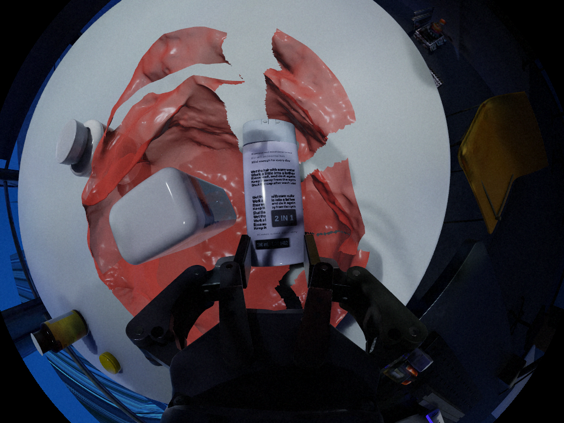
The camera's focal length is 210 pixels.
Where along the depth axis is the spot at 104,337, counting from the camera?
About 0.190 m.
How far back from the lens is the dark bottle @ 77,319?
About 0.176 m.
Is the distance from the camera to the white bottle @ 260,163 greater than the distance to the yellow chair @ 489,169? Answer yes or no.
No.
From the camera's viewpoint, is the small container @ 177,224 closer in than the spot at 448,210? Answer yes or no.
Yes.
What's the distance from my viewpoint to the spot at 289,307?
About 0.187 m.
